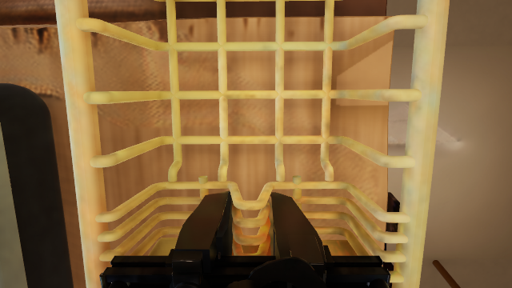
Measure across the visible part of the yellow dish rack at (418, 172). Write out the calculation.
True size ≈ 13.0 cm
Edge pixels: (70, 144), (435, 144)
Size in pixels = 435 - 70 = 365 px
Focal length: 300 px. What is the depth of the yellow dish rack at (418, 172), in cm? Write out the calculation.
Depth = focal length × true size / size in pixels = 300 × 13.0 / 365 = 10.7 cm
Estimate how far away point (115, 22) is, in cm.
17.5
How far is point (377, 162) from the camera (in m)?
0.11
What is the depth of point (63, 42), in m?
0.10
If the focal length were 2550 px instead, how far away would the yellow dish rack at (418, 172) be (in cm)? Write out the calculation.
Depth = focal length × true size / size in pixels = 2550 × 13.0 / 365 = 90.8 cm
